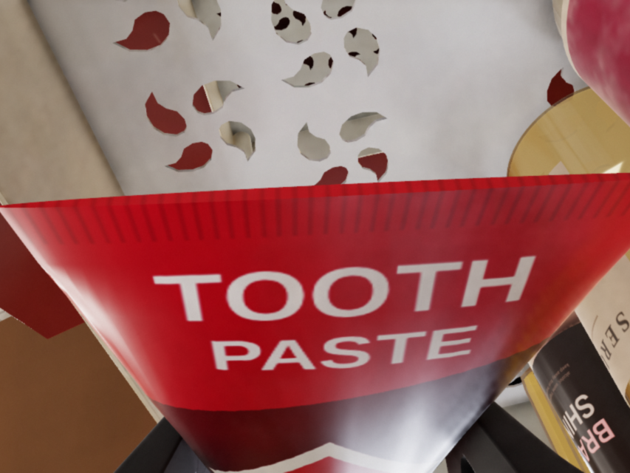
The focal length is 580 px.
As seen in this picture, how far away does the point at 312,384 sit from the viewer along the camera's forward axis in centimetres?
6.4

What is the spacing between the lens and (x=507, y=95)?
15.7 cm

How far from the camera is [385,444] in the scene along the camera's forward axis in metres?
0.077

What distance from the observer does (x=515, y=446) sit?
7.9 centimetres

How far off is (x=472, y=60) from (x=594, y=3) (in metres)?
0.041

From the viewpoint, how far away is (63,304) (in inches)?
22.65

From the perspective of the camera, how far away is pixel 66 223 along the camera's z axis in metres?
0.044

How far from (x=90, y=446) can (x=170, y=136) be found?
1.242 metres

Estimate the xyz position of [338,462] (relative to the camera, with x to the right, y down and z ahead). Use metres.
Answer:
(0.003, 0.031, 0.079)

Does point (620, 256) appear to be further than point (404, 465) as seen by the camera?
No

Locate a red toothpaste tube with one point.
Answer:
(437, 273)

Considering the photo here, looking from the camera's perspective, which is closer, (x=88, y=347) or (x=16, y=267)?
(x=16, y=267)

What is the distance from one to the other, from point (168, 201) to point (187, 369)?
1.02 inches

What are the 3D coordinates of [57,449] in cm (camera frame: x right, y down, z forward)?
(-54.7, 45.2, 125.4)

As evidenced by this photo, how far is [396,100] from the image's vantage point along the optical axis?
15.2cm

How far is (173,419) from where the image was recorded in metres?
0.075

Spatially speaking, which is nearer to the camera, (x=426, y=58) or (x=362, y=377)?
(x=362, y=377)

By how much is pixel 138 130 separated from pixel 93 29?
26 millimetres
